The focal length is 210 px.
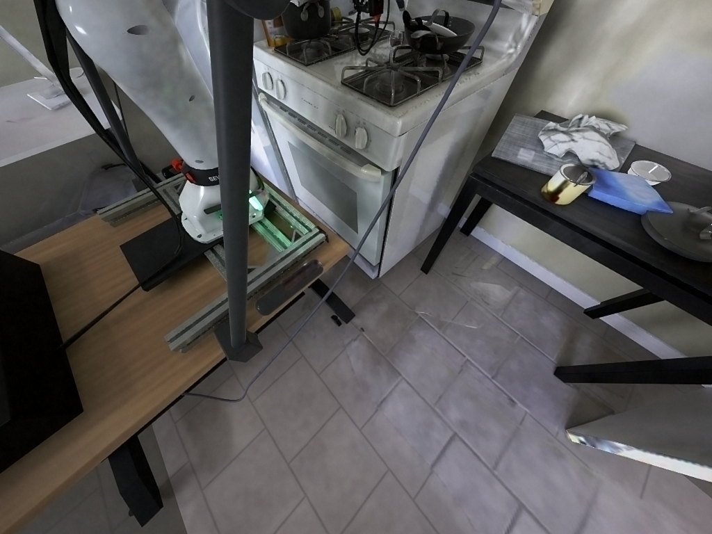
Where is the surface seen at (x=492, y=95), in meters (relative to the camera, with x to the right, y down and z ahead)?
(0.475, -0.595, 0.721)

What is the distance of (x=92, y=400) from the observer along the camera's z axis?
386 millimetres

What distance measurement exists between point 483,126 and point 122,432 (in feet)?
4.45

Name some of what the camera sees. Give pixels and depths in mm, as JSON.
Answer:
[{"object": "small white tub", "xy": [646, 167], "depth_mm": 652}, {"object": "crumpled towel", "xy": [559, 138], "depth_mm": 674}, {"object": "pot lid", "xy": [693, 227], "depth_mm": 515}, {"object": "frying pan", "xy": [439, 42], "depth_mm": 580}, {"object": "white stand", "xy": [55, 99], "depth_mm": 945}, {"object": "blue block", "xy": [642, 200], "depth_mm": 562}]

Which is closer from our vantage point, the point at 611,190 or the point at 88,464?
the point at 88,464

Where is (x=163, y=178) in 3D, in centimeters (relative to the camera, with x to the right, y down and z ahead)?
(-163.1, -75.2, 176.0)

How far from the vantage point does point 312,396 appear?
101.0cm

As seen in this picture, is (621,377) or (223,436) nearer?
(621,377)

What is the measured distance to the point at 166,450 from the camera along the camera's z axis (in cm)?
92.1

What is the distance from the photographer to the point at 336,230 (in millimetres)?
1205

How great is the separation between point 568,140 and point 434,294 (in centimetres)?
84.6

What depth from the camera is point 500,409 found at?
38.28 inches

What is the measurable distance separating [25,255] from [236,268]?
772 mm

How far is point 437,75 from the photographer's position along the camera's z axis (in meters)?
0.68

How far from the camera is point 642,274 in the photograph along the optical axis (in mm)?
551

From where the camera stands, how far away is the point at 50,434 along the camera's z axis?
1.169ft

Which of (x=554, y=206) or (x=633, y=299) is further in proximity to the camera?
(x=633, y=299)

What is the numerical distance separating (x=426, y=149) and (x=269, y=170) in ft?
3.14
